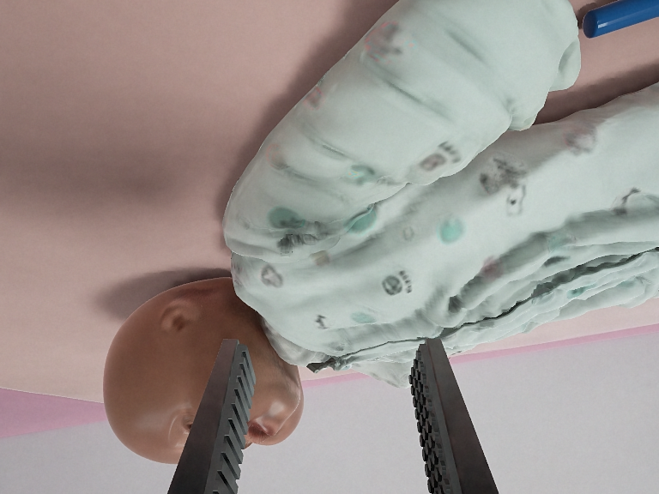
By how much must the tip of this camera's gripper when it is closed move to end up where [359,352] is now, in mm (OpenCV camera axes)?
(16, 23, 80)

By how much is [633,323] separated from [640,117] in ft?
2.141

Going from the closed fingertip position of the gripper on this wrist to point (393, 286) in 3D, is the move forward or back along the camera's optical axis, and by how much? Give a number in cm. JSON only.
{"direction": "forward", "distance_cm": 4.0}

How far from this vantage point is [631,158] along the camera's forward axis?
13.9 centimetres

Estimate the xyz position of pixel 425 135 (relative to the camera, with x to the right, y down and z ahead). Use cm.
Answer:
(2.8, -3.2, 10.3)

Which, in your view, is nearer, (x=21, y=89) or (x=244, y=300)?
(x=21, y=89)

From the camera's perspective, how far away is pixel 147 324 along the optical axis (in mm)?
221

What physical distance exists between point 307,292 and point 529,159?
11.4cm

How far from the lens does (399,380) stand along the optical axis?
269mm

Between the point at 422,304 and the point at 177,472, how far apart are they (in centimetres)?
12.4

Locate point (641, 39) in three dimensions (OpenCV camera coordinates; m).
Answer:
(0.119, -0.080, 0.136)

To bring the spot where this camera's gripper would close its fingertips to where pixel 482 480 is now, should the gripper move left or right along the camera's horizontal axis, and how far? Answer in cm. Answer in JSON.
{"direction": "right", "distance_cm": 3.6}

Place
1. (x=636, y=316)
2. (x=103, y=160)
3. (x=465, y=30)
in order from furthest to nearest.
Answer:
(x=636, y=316) > (x=103, y=160) > (x=465, y=30)

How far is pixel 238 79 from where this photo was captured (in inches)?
5.11

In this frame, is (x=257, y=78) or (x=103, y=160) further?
(x=103, y=160)

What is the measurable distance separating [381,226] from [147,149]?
107 millimetres

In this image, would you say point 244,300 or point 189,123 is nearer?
point 189,123

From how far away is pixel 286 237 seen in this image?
6.61 inches

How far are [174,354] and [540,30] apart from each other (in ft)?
0.730

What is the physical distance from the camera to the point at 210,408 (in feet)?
0.319

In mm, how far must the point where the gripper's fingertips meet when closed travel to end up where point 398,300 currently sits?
57

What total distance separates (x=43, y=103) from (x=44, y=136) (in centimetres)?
1.8

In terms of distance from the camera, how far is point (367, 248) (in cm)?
16.2

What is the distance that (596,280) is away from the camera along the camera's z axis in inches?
7.29

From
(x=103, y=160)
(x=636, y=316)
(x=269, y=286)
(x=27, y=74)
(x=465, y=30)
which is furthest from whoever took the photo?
(x=636, y=316)

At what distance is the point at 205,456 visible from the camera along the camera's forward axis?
0.290 ft

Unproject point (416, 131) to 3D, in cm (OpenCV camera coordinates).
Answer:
(2.5, -3.4, 10.3)
